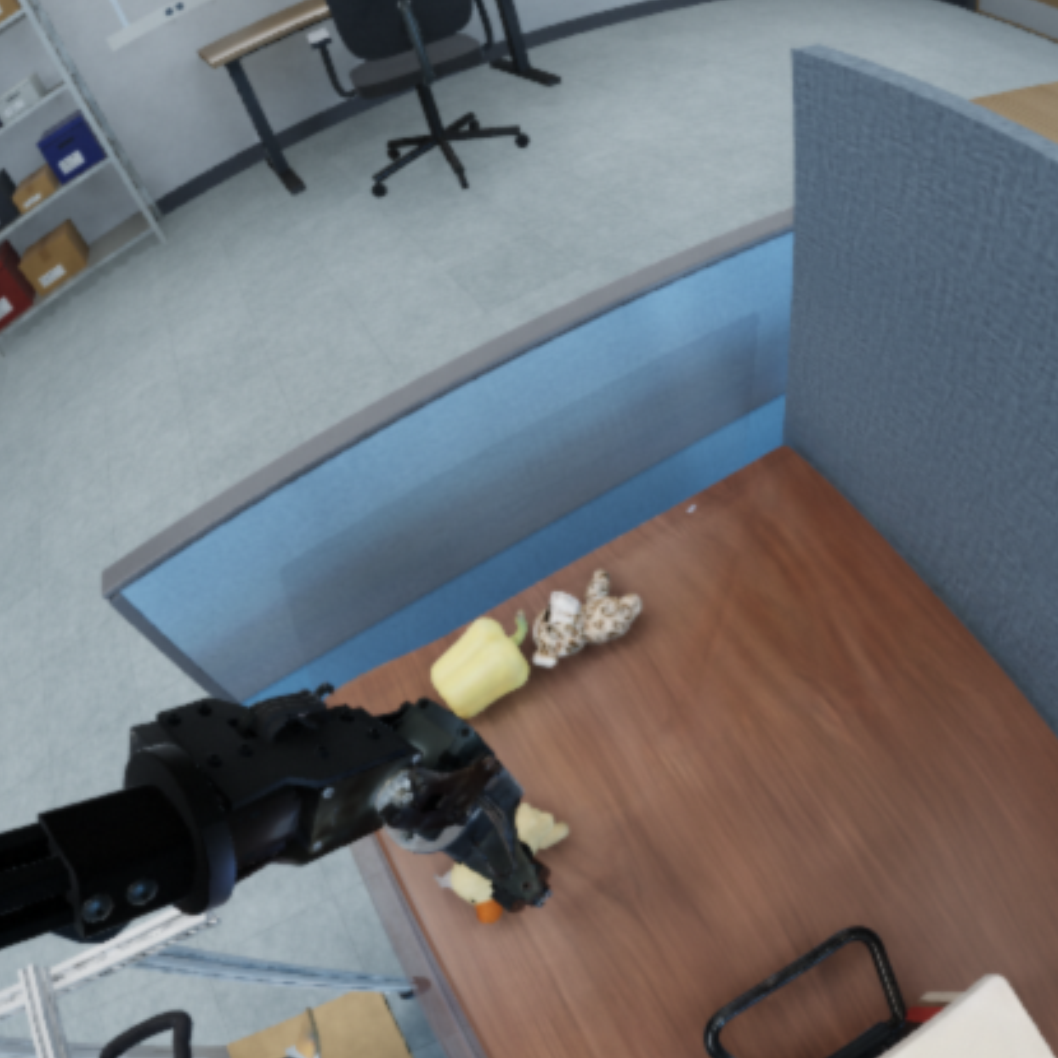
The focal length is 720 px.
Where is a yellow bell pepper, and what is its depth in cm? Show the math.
Pixel: (500, 661)
Endpoints: (438, 691), (522, 639)
Size in pixels = sqrt((522 - 438)^2 + (691 - 639)^2) = 99 px
True size: about 6.2 cm
Distance from the camera = focal length * true size / size in pixels = 720 * 6.2 / 99 = 45.1 cm
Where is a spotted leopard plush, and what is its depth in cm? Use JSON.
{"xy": [569, 620], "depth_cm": 44.2}
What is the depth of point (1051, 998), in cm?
27.9
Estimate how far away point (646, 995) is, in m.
0.35
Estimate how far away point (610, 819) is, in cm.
40.4
